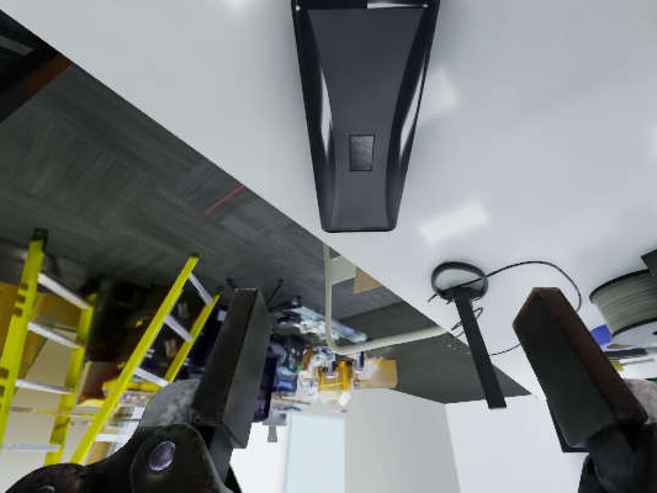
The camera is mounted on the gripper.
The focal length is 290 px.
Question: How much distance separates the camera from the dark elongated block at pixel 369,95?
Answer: 11.4cm.

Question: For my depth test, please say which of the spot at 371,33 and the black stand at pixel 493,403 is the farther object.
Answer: The black stand at pixel 493,403.

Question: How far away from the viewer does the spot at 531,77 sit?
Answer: 13.0cm.

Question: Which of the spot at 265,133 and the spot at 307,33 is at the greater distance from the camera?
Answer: The spot at 265,133.

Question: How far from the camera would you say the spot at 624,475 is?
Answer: 5.7cm.

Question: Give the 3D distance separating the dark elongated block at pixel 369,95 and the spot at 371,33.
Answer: 2.1cm.

